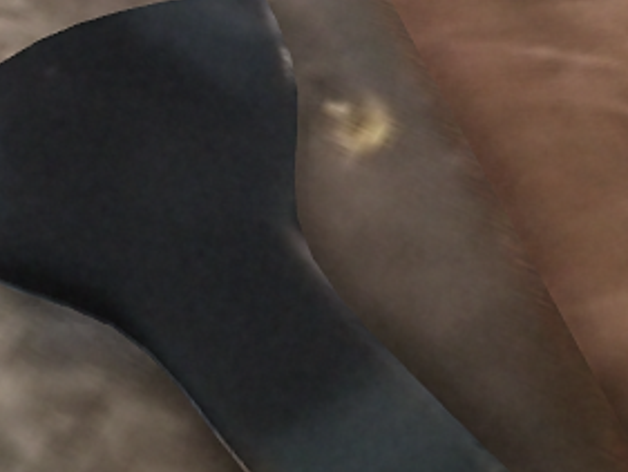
Depth to the spot at (1, 321), please. (in cm) 13.1 cm
Depth reading at the spot at (195, 374) (cm)? 12.8 cm
Find the difference in distance from the camera, the spot at (591, 233) versus the spot at (269, 468). (in cm) 4.1 cm
What's the length of the vector from the spot at (269, 468) to the spot at (591, 233) (cm)? 6.3 cm
Can you tell how far the spot at (108, 390) is from the camera (cm)? 12.8 cm
the depth at the spot at (242, 347) (cm)? 13.0 cm
Can you tell how far the spot at (32, 274) is from the camera (cm)? 13.2 cm
